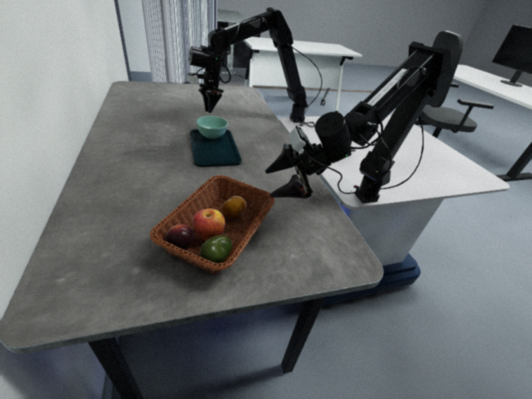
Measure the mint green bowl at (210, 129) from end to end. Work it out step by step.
Real size ≈ 10.8 cm
Edge pixels: (198, 127), (227, 127)
Apparent size = 227 - 198 = 29 px
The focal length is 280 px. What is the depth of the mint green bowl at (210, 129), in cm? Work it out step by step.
Depth = focal length · real size / apparent size = 280 · 10.8 / 29 = 104.3 cm
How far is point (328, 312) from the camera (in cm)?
139.8
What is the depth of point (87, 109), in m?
1.04
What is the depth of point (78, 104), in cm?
95.0
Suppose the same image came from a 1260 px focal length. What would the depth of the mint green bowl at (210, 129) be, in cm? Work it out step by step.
Depth = focal length · real size / apparent size = 1260 · 10.8 / 29 = 469.2 cm
